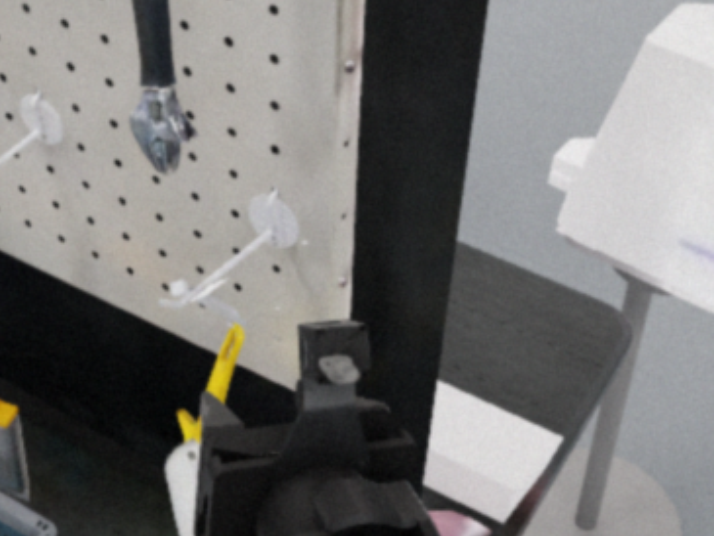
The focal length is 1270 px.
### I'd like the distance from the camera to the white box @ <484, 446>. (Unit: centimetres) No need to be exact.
108

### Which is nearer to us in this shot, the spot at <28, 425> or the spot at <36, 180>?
spot at <36, 180>

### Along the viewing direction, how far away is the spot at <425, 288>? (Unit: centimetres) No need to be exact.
78

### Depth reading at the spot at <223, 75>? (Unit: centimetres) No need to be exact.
70

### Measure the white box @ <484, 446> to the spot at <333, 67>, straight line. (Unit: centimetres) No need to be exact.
51

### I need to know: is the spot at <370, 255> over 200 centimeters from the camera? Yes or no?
no

